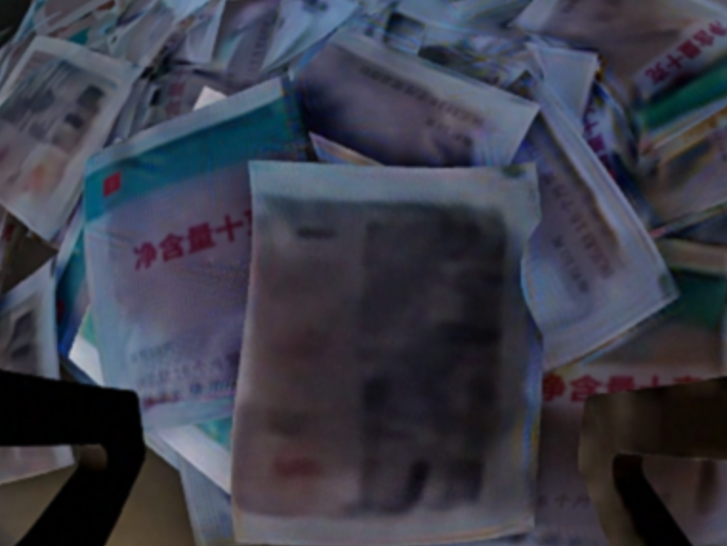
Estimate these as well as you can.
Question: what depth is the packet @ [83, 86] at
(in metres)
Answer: 0.19 m

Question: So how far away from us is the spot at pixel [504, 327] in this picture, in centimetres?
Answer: 13 cm

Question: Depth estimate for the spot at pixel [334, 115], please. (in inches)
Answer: 6 in

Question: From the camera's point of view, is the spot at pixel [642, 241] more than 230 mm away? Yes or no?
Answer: No

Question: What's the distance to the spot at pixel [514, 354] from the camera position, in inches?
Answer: 5 in

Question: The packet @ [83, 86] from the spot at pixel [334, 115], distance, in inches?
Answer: 5 in

